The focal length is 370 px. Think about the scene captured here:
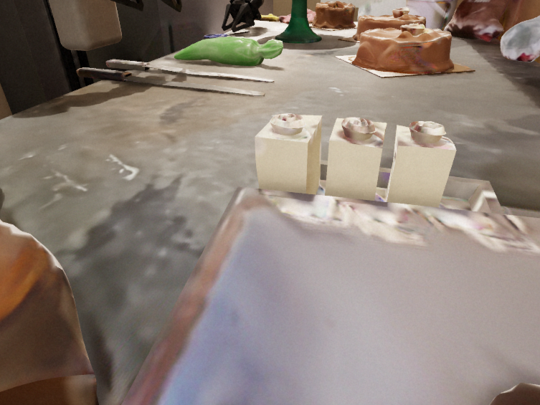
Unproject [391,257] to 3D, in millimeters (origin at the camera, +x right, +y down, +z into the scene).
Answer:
(71, 32, 213)

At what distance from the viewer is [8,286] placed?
0.656 feet

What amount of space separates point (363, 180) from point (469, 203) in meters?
0.12

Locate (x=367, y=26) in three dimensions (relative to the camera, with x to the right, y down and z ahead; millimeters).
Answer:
(270, -485, 1011)

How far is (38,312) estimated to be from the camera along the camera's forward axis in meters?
0.18

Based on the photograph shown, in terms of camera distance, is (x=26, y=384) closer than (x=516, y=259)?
Yes

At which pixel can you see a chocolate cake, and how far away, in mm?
(403, 46), 706 mm

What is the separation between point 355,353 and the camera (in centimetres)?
16.0

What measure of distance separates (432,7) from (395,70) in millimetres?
666

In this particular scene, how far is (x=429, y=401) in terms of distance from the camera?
142mm

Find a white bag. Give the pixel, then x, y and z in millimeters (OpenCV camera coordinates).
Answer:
(531, 36), at (574, -364, 801)

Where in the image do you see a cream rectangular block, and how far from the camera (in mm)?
(424, 148), 255 mm

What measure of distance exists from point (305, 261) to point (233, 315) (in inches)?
2.14

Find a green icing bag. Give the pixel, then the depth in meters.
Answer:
(241, 49), 0.765 meters

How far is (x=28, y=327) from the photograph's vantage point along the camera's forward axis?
170 mm

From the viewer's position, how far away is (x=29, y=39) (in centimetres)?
102.8

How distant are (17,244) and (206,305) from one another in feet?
0.42

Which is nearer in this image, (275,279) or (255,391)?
(255,391)

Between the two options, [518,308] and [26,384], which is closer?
[26,384]

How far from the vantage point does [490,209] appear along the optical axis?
0.29 metres

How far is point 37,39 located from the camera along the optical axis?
1.02 metres
